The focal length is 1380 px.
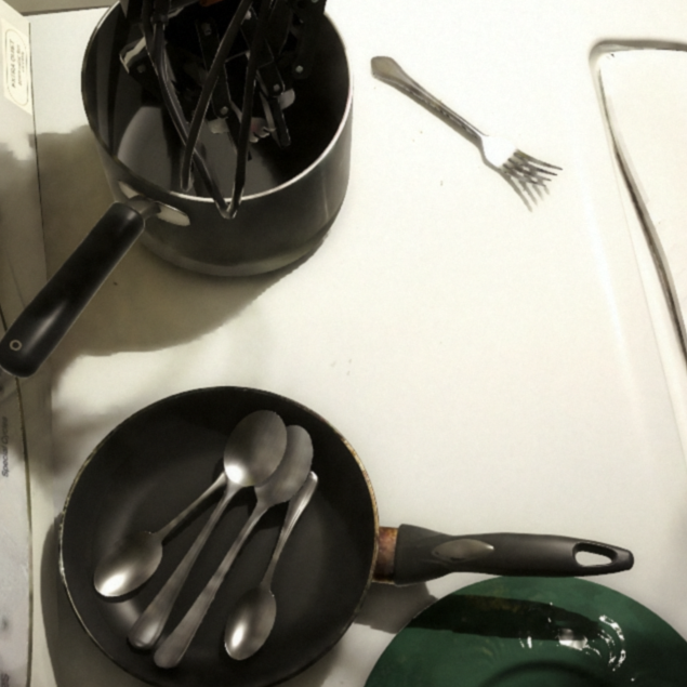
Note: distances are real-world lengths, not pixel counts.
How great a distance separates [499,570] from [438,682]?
0.08 metres

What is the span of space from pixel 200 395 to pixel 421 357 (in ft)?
0.52

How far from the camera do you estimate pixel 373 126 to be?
1043 mm

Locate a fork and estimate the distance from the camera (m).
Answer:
(390, 70), 1.058 m

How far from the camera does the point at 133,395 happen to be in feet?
3.13

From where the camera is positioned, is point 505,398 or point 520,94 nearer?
point 505,398

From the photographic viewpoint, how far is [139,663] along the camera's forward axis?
0.85m

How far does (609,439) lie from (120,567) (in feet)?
1.11

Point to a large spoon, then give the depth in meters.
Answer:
[299, 458], 0.911 meters

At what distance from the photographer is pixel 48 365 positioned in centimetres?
96.2

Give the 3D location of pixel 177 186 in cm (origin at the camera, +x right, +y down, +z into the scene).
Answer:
(-12.2, -11.6, 101.6)

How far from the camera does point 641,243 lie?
103.2cm

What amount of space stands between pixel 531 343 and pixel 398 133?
0.644 ft

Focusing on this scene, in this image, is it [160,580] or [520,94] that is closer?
[160,580]

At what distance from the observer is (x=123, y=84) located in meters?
1.01

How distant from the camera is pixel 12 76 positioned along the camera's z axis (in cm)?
104.0

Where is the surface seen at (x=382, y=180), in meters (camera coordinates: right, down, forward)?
(0.029, -0.121, 1.024)

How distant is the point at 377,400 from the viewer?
0.95 metres
